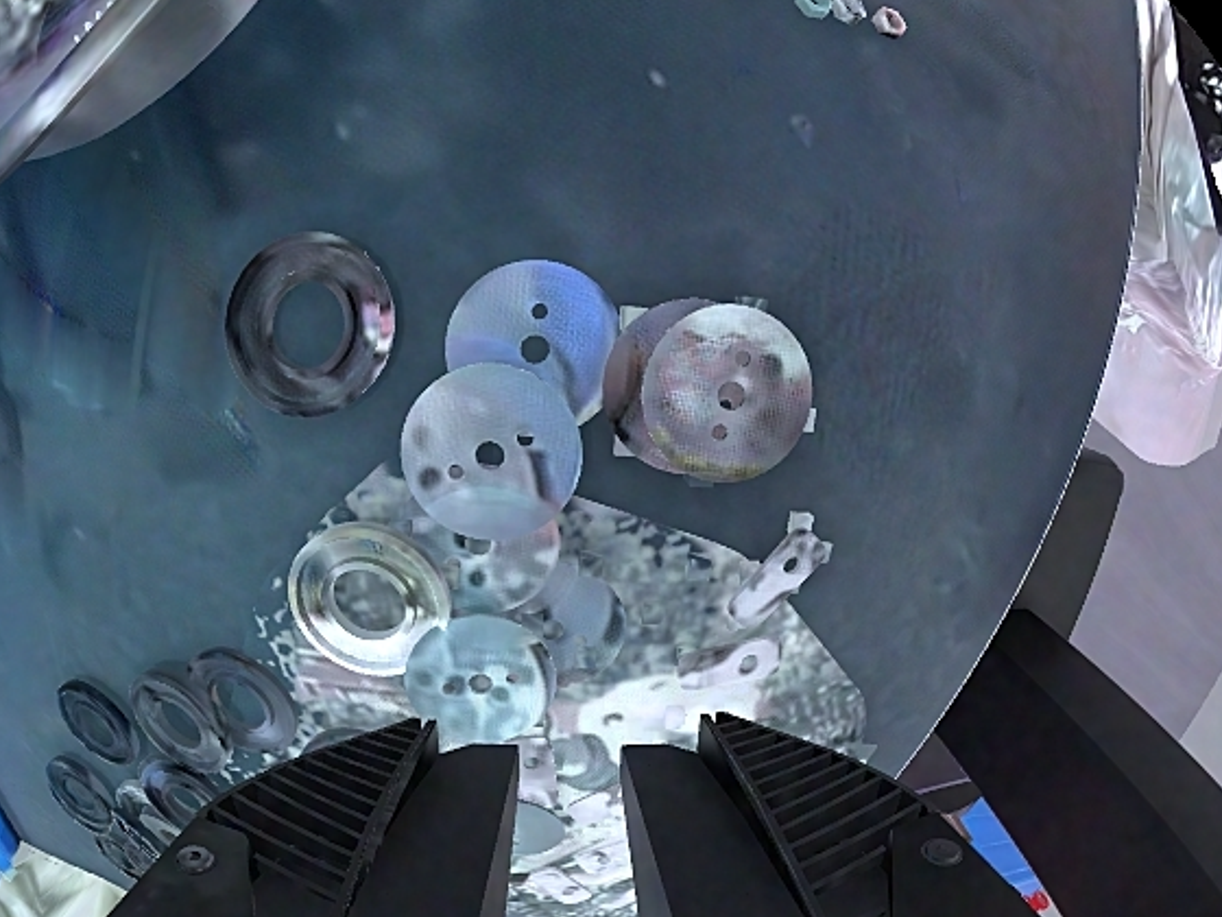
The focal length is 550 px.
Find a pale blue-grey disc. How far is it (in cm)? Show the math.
Location: (520, 647)
Edges: (404, 677), (556, 677)
Size in the image = 556 − 404 = 152 px
Real size ≈ 4.4 cm
Distance = focal length × real size ÷ size in the image = 550 × 4.4 ÷ 152 = 15.9 cm
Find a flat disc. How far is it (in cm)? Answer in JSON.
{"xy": [675, 402], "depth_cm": 12.7}
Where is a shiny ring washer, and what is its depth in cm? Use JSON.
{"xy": [385, 549], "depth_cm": 14.0}
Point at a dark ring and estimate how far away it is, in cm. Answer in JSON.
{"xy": [267, 376], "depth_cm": 12.7}
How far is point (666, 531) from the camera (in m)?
0.149
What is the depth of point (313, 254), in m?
0.117
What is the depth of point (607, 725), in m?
0.174
